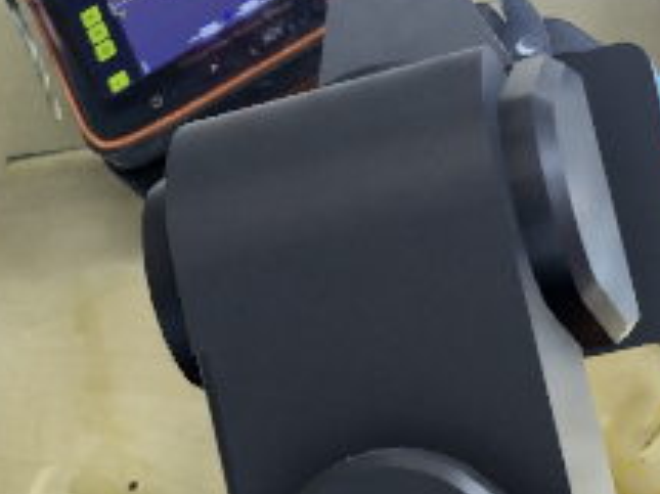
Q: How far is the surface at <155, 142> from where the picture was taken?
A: roughly 63.0 cm
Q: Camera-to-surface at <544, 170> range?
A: roughly 30.1 cm
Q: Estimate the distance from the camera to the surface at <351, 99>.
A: roughly 31.1 cm
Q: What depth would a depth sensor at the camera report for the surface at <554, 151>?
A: roughly 30.4 cm
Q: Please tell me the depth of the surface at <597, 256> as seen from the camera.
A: roughly 32.2 cm
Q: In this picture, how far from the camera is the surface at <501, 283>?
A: roughly 29.3 cm
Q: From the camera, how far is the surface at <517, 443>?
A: roughly 29.3 cm
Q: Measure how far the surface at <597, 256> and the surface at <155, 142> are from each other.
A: roughly 32.9 cm
